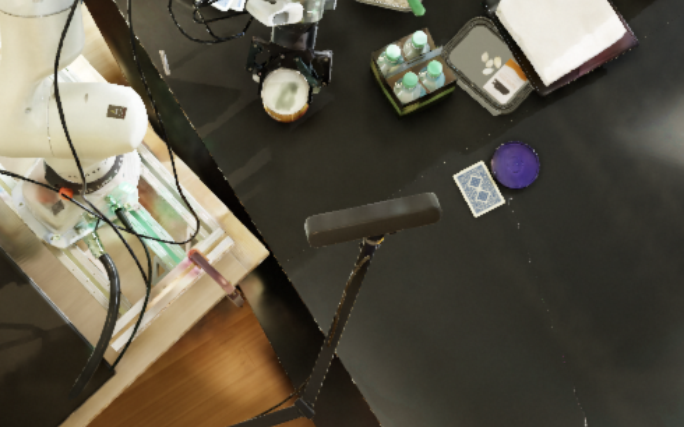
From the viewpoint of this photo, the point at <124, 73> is 250 cm away.
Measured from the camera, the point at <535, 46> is 212 cm away.
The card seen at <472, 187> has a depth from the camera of 216 cm.
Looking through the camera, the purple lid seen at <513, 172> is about 216 cm away.
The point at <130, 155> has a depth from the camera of 202 cm.
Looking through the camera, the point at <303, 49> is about 203 cm away.
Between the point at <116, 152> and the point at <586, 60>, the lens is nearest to the point at <116, 152>.
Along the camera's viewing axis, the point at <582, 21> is 212 cm out.
